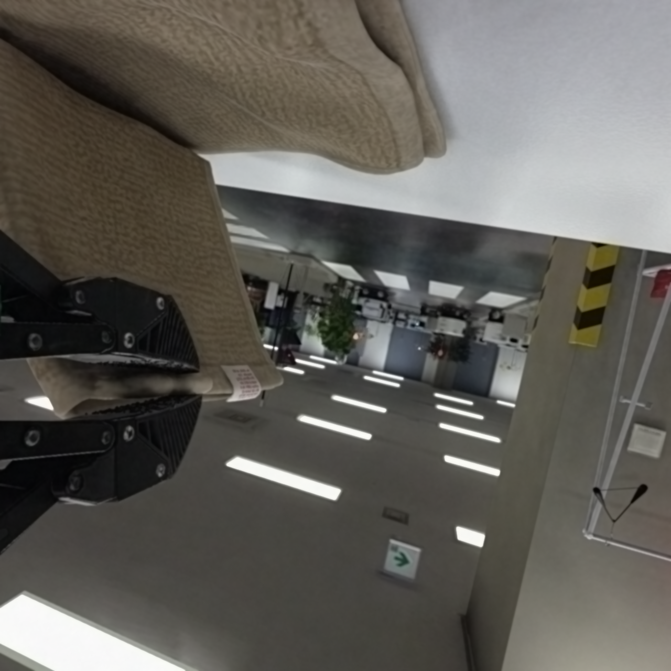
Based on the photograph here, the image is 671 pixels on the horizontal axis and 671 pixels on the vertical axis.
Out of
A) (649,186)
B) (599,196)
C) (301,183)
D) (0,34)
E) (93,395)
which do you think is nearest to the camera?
(93,395)

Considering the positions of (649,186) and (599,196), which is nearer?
(649,186)

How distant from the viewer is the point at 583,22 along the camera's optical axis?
5.90 inches

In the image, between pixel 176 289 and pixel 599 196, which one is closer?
pixel 176 289

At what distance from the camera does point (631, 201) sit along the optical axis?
28.4cm

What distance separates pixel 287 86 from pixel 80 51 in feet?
0.402

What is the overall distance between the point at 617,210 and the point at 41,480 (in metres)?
0.379

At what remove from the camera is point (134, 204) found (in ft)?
0.800

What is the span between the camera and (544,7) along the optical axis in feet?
0.483

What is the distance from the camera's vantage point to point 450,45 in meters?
0.176

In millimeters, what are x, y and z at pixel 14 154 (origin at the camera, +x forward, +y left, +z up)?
(180, 146, 82)

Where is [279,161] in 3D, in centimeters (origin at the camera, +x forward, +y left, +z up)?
(35.6, 5.1, 15.7)

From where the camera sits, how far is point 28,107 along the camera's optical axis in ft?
0.650

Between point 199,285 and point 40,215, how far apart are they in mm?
96

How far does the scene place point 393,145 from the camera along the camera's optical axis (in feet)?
0.785

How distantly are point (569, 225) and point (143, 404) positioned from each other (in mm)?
371

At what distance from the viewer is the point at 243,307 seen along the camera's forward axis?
296 mm
